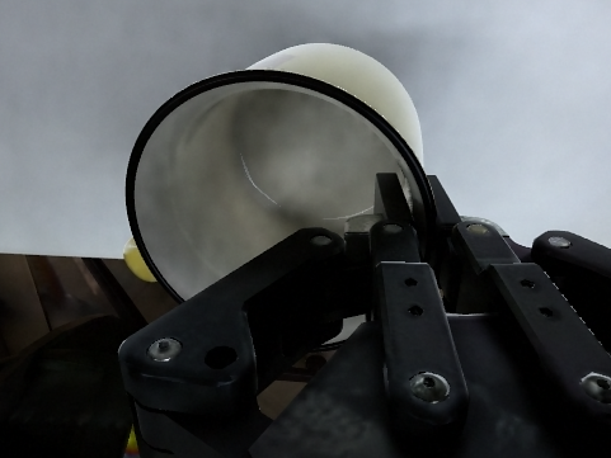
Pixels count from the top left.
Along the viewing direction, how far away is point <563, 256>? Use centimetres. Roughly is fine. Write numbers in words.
Twelve centimetres.

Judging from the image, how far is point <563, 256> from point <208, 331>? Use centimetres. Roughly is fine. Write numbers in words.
Eight centimetres.

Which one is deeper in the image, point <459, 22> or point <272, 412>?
Point <272, 412>.

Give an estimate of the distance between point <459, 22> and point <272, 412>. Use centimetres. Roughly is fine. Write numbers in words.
One hundred thirty-seven centimetres.

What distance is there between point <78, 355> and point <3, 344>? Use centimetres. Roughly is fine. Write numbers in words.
Eighty-nine centimetres.

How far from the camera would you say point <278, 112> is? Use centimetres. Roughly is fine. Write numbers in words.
Twenty-two centimetres.

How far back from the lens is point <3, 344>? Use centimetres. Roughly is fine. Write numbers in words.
One hundred forty-seven centimetres.

